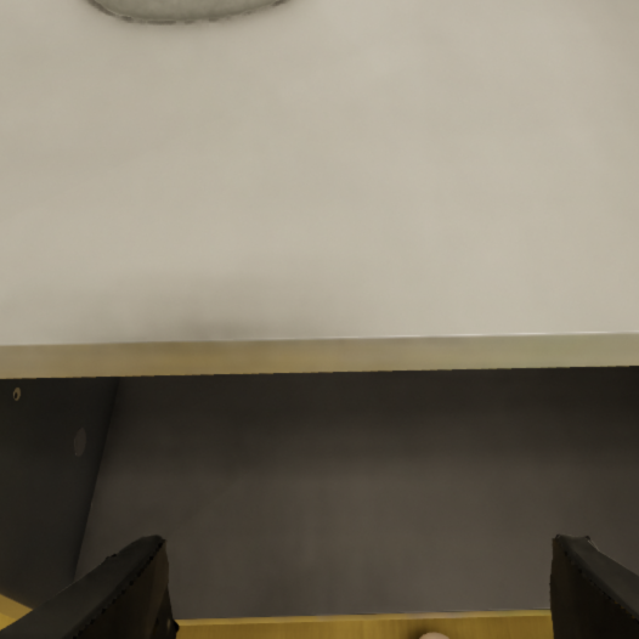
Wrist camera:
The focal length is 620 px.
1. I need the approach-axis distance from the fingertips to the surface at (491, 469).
195 millimeters
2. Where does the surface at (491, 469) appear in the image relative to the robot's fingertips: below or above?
above
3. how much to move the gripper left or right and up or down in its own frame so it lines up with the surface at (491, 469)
68 millimeters to the right, 110 millimeters down
